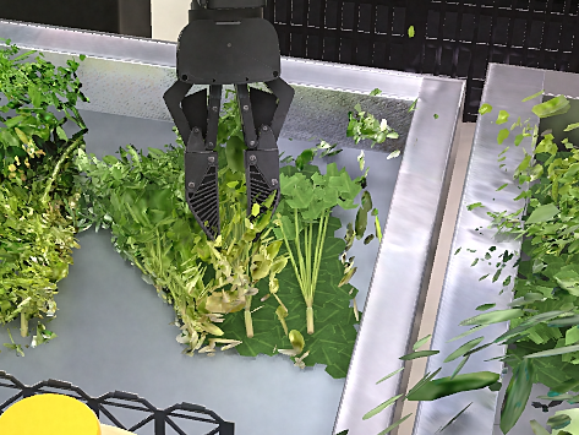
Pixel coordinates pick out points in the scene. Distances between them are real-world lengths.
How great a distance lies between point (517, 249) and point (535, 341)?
69 mm

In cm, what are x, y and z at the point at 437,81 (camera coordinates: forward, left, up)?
(146.1, -12.6, 11.5)

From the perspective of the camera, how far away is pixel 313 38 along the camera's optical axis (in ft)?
9.450

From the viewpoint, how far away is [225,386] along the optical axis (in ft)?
4.104

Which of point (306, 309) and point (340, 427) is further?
point (306, 309)

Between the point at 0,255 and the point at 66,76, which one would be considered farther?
the point at 66,76

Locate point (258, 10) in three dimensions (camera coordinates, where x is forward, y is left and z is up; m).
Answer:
(1.278, 0.023, 0.154)

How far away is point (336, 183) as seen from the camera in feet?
4.663

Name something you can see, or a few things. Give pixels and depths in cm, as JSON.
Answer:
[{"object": "cilantro plant", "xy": [236, 249], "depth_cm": 128.8}]

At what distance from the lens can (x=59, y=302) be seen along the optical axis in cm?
131.6

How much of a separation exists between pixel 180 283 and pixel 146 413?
12.6 cm

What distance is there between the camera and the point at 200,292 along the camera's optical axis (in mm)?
1300

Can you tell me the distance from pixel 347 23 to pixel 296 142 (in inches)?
57.48

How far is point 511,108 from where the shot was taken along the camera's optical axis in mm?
1385

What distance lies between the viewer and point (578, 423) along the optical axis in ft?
3.647

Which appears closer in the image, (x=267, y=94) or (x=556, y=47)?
(x=267, y=94)

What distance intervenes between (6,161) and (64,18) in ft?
1.275

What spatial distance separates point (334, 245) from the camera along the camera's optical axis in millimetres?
1375
